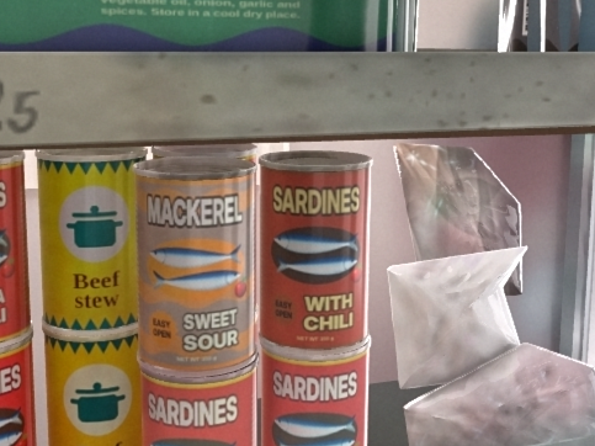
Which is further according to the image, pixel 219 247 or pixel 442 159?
pixel 442 159

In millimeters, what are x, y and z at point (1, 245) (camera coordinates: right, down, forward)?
(-134, 10, 405)

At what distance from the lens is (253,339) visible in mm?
396

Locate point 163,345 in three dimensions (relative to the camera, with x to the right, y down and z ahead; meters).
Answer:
(-0.057, 0.052, 0.378)

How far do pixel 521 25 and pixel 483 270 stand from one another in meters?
0.455

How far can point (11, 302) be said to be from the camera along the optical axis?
0.414 m

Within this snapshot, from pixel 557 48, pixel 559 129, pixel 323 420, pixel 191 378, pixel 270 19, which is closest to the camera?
pixel 270 19

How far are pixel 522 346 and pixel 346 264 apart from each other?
45.1cm

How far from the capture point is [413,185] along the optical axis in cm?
90.8

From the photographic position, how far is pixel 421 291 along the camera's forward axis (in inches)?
31.49

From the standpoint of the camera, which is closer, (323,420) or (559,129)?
(559,129)

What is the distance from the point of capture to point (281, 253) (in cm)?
39.8

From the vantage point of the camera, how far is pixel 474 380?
799mm

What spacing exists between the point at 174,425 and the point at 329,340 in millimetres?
77

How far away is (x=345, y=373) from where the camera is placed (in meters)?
0.409

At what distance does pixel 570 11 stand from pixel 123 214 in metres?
0.223

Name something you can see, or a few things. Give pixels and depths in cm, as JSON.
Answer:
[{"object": "grey orange fish can", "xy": [216, 334], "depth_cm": 37.6}]

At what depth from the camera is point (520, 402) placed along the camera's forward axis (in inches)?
30.52
